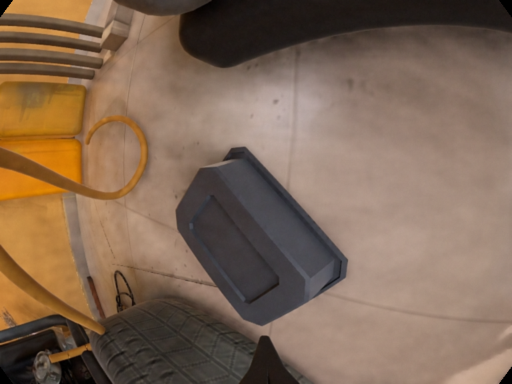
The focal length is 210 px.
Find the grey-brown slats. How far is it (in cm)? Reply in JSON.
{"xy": [60, 60], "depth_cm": 38.9}
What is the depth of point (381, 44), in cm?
14.3
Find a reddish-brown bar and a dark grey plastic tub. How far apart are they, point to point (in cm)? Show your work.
Reddish-brown bar: at (95, 299), depth ≈ 91.4 cm
Dark grey plastic tub: at (280, 257), depth ≈ 16.5 cm
Gap in the image plane ≈ 115.1 cm
Depth gap = 91.4 − 16.5 = 74.9 cm
Total distance = √(gap in the image plane² + depth gap²) = √(115.1² + 74.9²) = 137.3 cm
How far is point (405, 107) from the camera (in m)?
0.144
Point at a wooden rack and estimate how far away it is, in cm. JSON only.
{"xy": [115, 35], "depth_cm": 37.8}
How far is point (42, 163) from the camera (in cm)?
52.4
